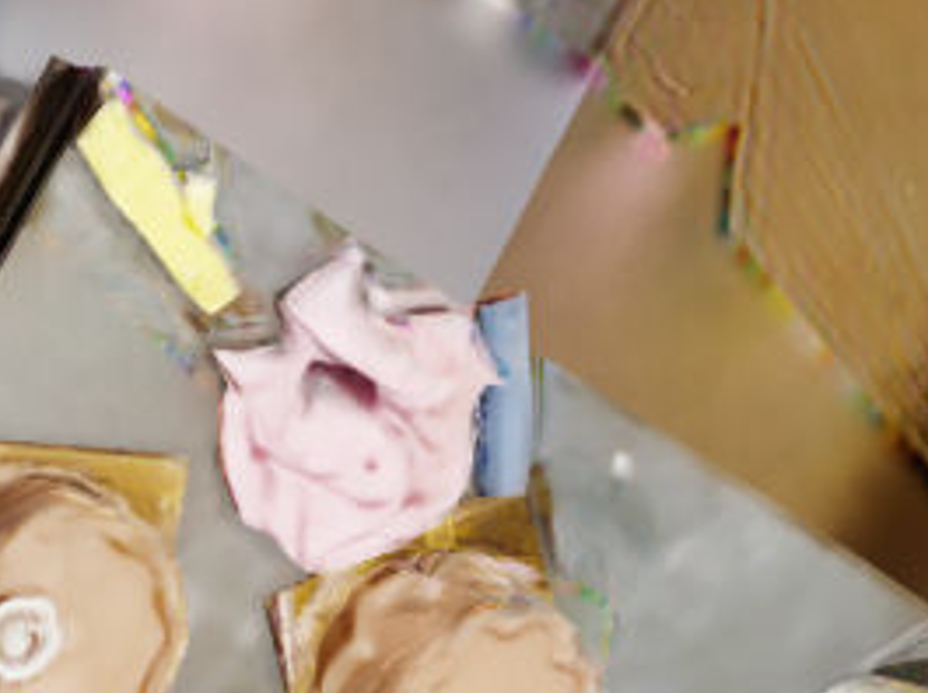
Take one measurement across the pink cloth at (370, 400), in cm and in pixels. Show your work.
Actual size ≈ 15.7 cm
Endpoints: (231, 502), (472, 328)
Apparent size = √((472 - 231)² + (502 - 328)²) = 297 px
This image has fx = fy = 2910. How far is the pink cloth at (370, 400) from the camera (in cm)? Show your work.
Depth = focal length · actual size / apparent size = 2910 · 15.7 / 297 = 153.8 cm
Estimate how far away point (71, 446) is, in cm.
143.4
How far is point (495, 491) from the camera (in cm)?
154.0
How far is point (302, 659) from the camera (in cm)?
151.1
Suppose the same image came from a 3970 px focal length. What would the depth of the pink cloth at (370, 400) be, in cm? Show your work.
Depth = focal length · actual size / apparent size = 3970 · 15.7 / 297 = 209.9 cm
